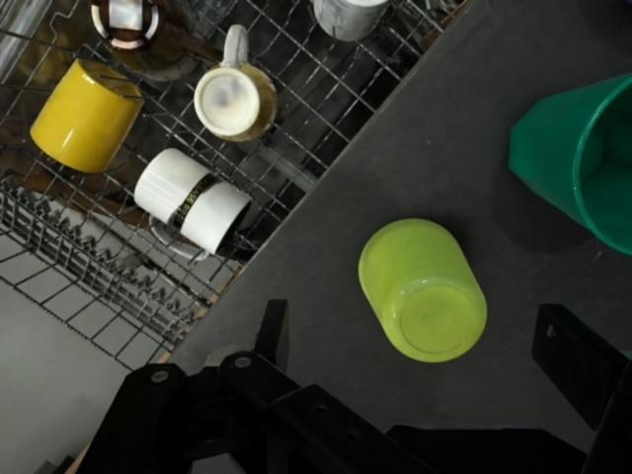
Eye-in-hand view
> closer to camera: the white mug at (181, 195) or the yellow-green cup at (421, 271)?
The yellow-green cup.
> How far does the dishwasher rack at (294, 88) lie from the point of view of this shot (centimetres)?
59.8 centimetres.
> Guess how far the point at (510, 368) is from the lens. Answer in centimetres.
34.3 centimetres.
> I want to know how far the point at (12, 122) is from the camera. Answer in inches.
22.6 inches.
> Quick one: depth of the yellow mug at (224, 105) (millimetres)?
431 millimetres.
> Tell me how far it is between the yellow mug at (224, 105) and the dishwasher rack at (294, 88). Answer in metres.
0.192 metres.
